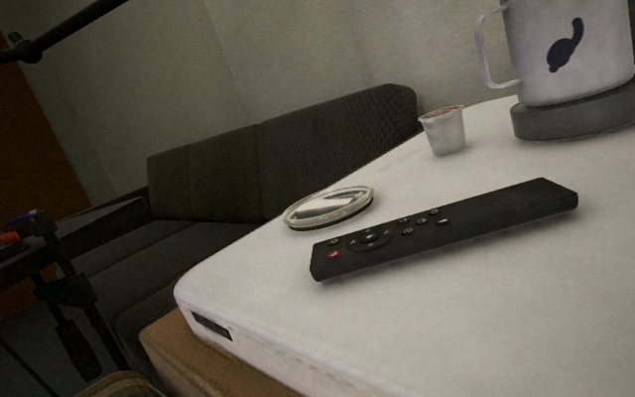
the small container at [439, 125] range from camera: 40.2 centimeters
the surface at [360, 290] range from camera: 21.0 centimeters
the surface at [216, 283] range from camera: 29.0 centimeters
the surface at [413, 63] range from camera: 94.2 centimeters
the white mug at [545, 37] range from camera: 30.9 centimeters
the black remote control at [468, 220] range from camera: 21.2 centimeters
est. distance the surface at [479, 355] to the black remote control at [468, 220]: 9.0 centimeters
